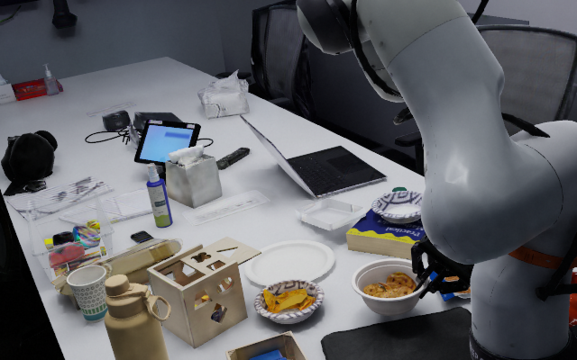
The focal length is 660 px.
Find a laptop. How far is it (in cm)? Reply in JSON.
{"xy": [303, 170], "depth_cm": 214.8}
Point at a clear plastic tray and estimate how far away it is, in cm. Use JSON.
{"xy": [331, 220], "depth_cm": 174.2}
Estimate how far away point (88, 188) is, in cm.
226.7
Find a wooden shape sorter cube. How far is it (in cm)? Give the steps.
Pixel: (196, 319)
Edge pixels: (190, 247), (230, 327)
Span in pixels = √((230 − 190)² + (327 − 247)²) = 89 px
Physical span ≈ 19.7 cm
Depth = focal length × physical span / span in pixels = 660 × 19.7 / 89 = 146.1 cm
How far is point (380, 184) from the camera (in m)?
1.99
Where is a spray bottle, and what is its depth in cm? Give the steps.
Pixel: (159, 196)
Edge pixels: (150, 162), (165, 227)
Span in pixels = √((165 − 150)² + (227 − 162)²) = 67 px
Physical span ≈ 19.5 cm
Depth = focal length × physical span / span in pixels = 660 × 19.5 / 67 = 192.1 cm
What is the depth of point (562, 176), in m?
0.70
